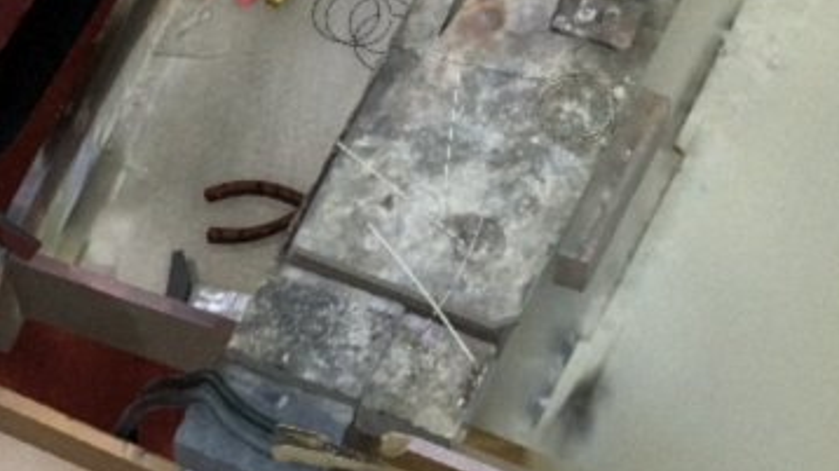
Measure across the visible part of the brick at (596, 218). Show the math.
True size ≈ 18.1 cm
Opposite edges: (562, 287), (660, 95)
Apparent size = sqrt((660 - 562)^2 + (287 - 95)^2) = 216 px
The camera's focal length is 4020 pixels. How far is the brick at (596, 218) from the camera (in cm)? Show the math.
Distance from the camera = focal length * true size / apparent size = 4020 * 18.1 / 216 = 336.9 cm
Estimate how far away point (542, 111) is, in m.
3.345
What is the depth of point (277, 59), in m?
3.584
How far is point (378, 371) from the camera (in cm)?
323.6
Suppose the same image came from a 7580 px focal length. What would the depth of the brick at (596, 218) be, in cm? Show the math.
Distance from the camera = focal length * true size / apparent size = 7580 * 18.1 / 216 = 635.2 cm
